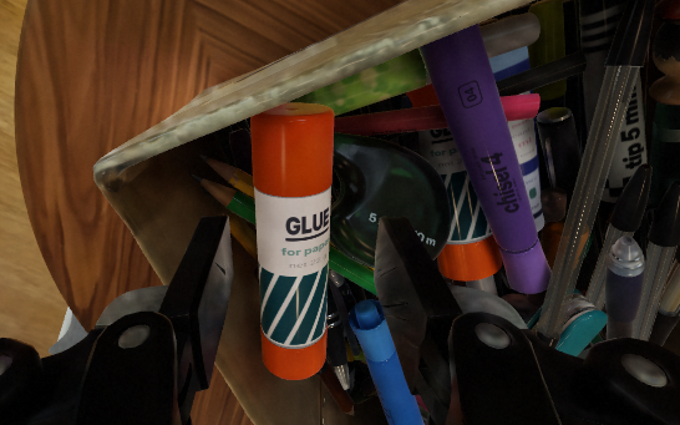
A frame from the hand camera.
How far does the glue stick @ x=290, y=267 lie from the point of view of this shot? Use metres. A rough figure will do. Roughly 0.13 metres.
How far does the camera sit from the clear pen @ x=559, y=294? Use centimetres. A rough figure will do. Roughly 16 centimetres.
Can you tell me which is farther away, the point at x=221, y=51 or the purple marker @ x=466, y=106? The point at x=221, y=51.
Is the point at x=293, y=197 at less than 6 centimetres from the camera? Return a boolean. False
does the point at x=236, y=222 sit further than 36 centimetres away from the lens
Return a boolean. False
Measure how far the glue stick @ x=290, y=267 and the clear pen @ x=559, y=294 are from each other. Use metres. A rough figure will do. Roughly 0.11 metres.
